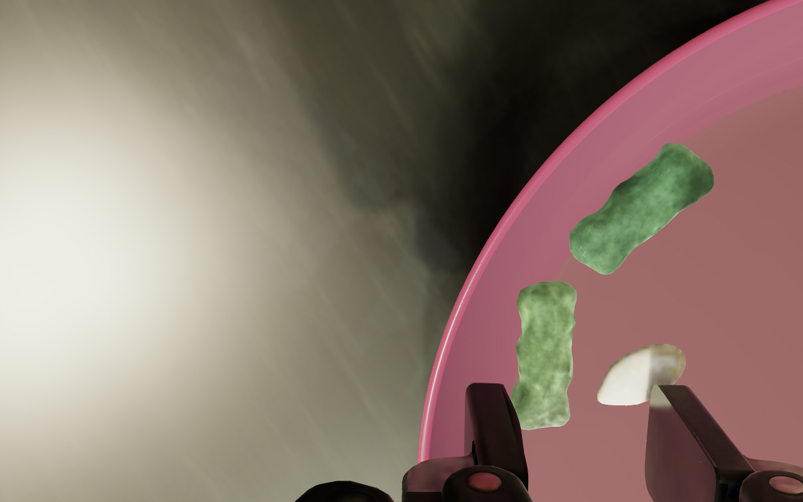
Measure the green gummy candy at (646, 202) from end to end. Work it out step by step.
Actual span ≈ 2.8 cm
Edge pixels: (580, 261), (699, 157)
Apparent span = sqrt((699 - 580)^2 + (261 - 157)^2) = 158 px
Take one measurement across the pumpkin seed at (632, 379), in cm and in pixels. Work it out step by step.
Actual span ≈ 1.9 cm
Edge pixels: (600, 402), (679, 348)
Apparent span = sqrt((679 - 600)^2 + (402 - 348)^2) = 96 px
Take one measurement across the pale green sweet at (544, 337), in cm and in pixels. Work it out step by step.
Actual span ≈ 2.9 cm
Edge pixels: (539, 427), (548, 281)
Apparent span = sqrt((548 - 539)^2 + (427 - 281)^2) = 146 px
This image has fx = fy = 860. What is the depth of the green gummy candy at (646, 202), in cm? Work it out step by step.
Distance from the camera = focal length * actual span / apparent span = 860 * 2.8 / 158 = 15.2 cm
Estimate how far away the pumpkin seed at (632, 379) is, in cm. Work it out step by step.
Distance from the camera = focal length * actual span / apparent span = 860 * 1.9 / 96 = 17.0 cm
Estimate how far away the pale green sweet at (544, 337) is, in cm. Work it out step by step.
Distance from the camera = focal length * actual span / apparent span = 860 * 2.9 / 146 = 17.1 cm
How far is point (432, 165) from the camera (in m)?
0.17
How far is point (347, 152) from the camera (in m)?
0.17
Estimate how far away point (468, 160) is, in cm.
16.7
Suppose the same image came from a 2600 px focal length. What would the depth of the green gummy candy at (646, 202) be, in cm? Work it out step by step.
Distance from the camera = focal length * actual span / apparent span = 2600 * 2.8 / 158 = 46.1 cm
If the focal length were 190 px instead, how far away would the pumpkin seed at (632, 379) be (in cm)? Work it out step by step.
Distance from the camera = focal length * actual span / apparent span = 190 * 1.9 / 96 = 3.8 cm
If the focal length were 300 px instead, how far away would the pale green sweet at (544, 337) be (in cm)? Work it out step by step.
Distance from the camera = focal length * actual span / apparent span = 300 * 2.9 / 146 = 6.0 cm
